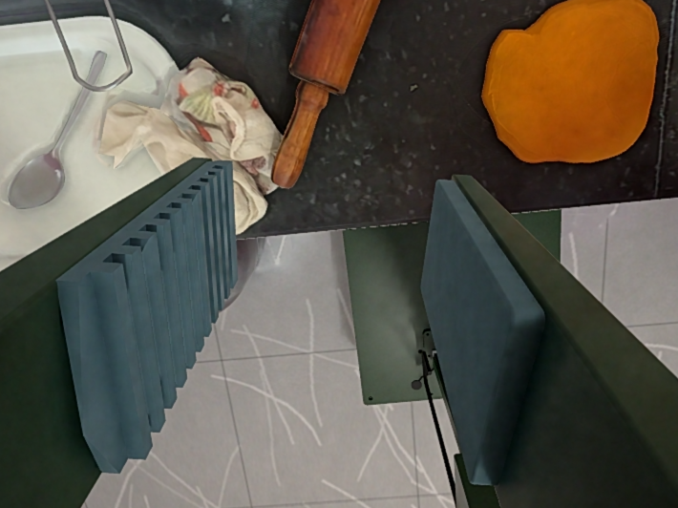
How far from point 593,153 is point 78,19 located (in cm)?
48.5

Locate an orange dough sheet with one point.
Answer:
[533,88]

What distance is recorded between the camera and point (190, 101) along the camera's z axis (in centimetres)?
40.5

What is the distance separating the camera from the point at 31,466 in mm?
39

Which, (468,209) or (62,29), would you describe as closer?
(468,209)

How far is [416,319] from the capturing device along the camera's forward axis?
1138 millimetres

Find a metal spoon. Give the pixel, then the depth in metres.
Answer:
(46, 169), 0.461 metres

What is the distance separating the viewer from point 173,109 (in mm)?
411

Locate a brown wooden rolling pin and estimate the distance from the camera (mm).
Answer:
(327, 37), 372 mm

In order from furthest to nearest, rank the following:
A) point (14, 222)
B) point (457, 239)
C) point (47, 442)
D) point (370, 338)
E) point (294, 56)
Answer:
point (370, 338) > point (14, 222) > point (294, 56) > point (457, 239) > point (47, 442)

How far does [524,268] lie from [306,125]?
0.382 metres

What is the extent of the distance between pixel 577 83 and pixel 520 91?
0.051 meters

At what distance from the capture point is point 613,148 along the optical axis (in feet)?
1.416

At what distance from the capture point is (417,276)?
1106 mm

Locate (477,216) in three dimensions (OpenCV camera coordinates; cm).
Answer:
(2.0, -0.5, 6.4)

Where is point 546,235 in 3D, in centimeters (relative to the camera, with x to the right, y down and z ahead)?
(49.0, -4.4, 106.5)

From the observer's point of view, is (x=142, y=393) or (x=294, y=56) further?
(x=294, y=56)

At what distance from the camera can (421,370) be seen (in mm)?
1179

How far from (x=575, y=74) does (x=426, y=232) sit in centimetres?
66.9

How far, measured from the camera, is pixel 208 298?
73 millimetres
